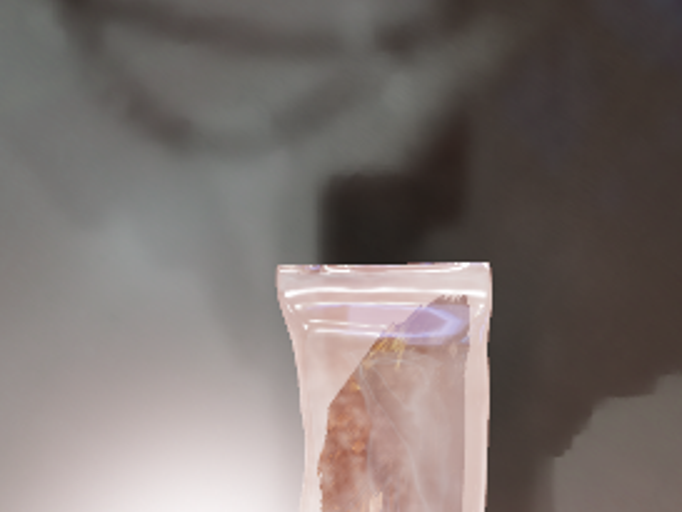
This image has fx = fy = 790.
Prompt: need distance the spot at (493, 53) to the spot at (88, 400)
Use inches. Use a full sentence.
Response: The estimated distance from the spot at (88, 400) to the spot at (493, 53) is 5.7 inches.

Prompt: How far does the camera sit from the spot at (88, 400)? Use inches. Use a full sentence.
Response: The spot at (88, 400) sits 8.8 inches from the camera.

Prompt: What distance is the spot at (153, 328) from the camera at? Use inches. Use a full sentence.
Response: Along the camera's viewing axis, the spot at (153, 328) is 8.7 inches out.

